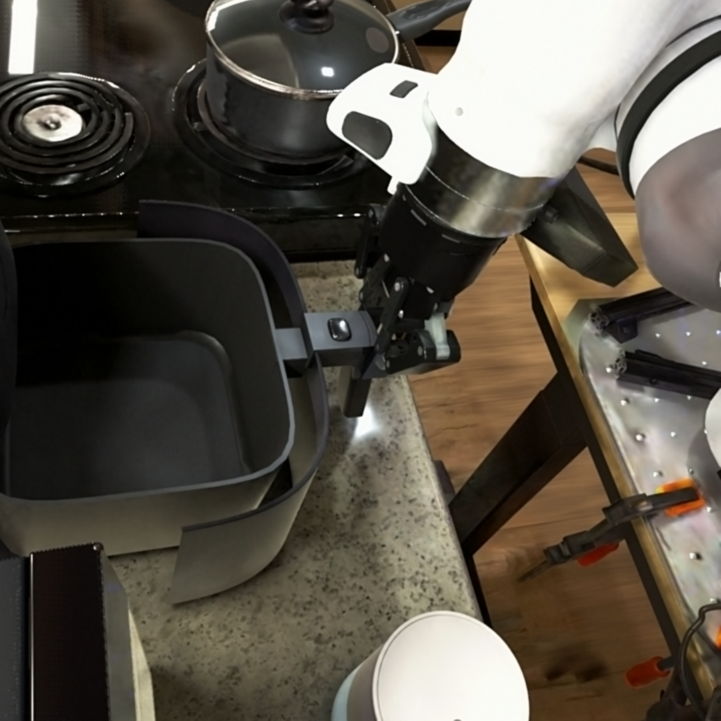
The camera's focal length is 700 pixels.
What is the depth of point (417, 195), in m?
0.39
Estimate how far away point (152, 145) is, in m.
0.71
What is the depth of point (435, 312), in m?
0.45
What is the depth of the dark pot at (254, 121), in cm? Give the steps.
Actual size ≈ 15.9 cm
Edges: (206, 71), (348, 147)
Apparent size = √((348 − 206)² + (147 − 71)²) = 161 px
Distance = focal length × actual size / apparent size = 700 × 15.9 / 161 = 69.1 cm
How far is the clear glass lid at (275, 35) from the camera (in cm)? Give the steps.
Actual size ≈ 18.9 cm
Edges: (207, 35), (396, 35)
Apparent size = 396 − 207 = 189 px
Distance = focal length × actual size / apparent size = 700 × 18.9 / 189 = 70.0 cm
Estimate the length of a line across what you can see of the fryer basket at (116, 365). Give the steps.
Actual size ≈ 26.2 cm
Edges: (155, 548), (207, 206)
Apparent size = √((207 − 155)² + (548 − 206)²) = 346 px
